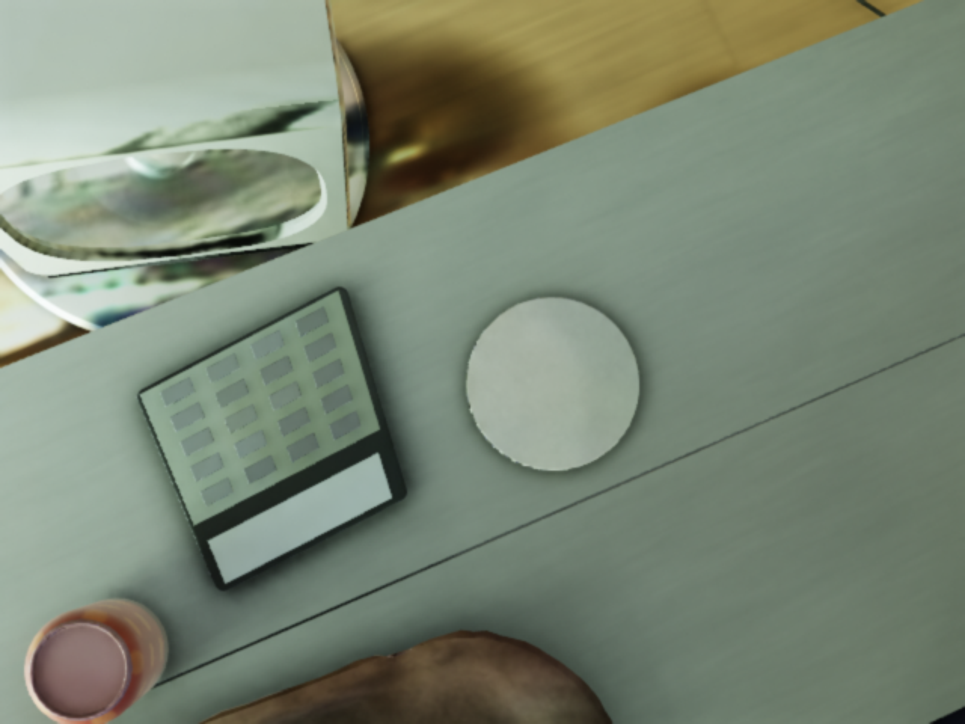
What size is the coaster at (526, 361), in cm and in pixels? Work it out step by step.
Actual span ≈ 11.6 cm
Edge pixels: (491, 444), (613, 322)
Span in pixels = √((613 − 491)² + (444 − 322)²) = 173 px
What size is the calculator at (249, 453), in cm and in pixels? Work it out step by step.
Actual span ≈ 14.4 cm
Edge pixels: (175, 491), (377, 390)
Span in pixels = √((377 − 175)² + (491 − 390)²) = 226 px
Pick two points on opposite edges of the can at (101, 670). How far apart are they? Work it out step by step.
Actual span ≈ 6.3 cm
Edge pixels: (71, 611), (122, 711)
Span in pixels = √((122 − 71)² + (711 − 611)²) = 112 px
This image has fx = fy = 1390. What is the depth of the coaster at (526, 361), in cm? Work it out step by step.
Distance from the camera = focal length × actual span / span in pixels = 1390 × 11.6 / 173 = 93.2 cm
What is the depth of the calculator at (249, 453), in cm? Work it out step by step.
Distance from the camera = focal length × actual span / span in pixels = 1390 × 14.4 / 226 = 88.6 cm
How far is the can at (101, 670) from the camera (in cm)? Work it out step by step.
Distance from the camera = focal length × actual span / span in pixels = 1390 × 6.3 / 112 = 78.2 cm
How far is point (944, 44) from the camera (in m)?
0.99
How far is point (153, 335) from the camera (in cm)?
91.5
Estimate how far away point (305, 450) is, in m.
0.90
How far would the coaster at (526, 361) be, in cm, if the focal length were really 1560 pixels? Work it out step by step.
Distance from the camera = focal length × actual span / span in pixels = 1560 × 11.6 / 173 = 104.6 cm
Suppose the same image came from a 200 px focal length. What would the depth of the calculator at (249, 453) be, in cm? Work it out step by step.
Distance from the camera = focal length × actual span / span in pixels = 200 × 14.4 / 226 = 12.7 cm
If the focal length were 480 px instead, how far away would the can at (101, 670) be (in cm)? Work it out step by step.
Distance from the camera = focal length × actual span / span in pixels = 480 × 6.3 / 112 = 27.0 cm
